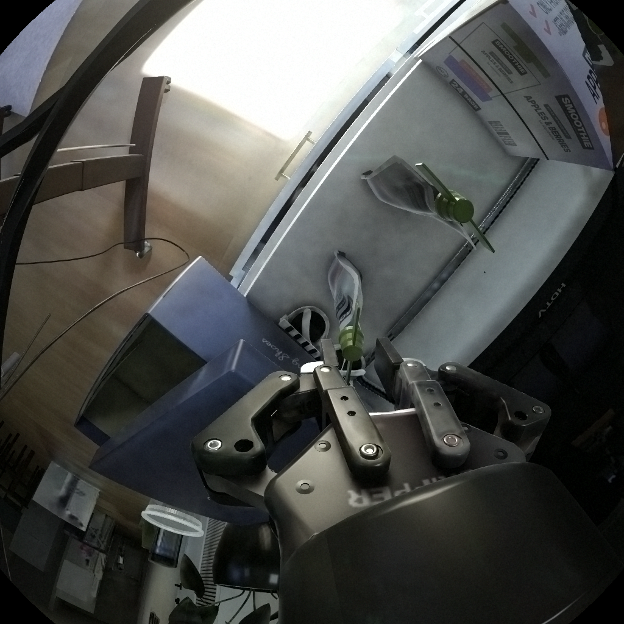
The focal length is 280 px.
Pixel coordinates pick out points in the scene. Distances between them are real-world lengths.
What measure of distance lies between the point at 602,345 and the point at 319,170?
0.425 meters

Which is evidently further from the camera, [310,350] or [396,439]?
[310,350]

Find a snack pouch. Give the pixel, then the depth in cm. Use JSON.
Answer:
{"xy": [347, 312], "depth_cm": 19.9}

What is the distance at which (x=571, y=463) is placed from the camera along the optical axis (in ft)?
0.456

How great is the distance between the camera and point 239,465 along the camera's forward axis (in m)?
0.072

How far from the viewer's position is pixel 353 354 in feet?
0.558

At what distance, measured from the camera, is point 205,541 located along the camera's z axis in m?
0.978

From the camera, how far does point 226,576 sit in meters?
0.342

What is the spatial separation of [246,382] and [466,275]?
259mm

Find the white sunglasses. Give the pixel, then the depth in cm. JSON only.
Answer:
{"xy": [305, 319], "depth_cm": 28.7}

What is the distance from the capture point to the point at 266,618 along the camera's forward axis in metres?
0.273

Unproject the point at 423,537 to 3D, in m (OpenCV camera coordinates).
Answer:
(0.016, 0.032, 0.028)

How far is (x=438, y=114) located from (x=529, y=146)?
0.299 ft

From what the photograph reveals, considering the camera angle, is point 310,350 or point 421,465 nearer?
point 421,465

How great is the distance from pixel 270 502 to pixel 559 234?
1.333 feet

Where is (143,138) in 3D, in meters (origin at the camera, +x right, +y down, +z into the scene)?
(-0.494, -0.510, 0.599)

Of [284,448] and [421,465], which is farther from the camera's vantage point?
[284,448]

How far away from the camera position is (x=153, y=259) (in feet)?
2.899

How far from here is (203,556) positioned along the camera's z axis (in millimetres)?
896
